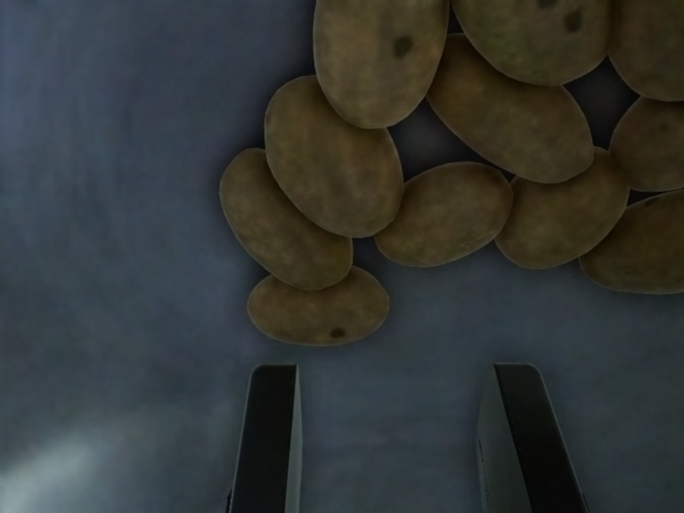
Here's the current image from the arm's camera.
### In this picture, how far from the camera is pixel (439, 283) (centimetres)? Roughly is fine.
10

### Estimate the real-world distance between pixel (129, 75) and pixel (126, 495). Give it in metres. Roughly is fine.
0.07

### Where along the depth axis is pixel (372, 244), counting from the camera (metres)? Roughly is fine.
0.09

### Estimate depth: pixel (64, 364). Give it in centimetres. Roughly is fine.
9

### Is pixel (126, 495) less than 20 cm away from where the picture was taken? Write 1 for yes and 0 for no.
1

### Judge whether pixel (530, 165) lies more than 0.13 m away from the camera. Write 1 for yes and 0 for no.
0

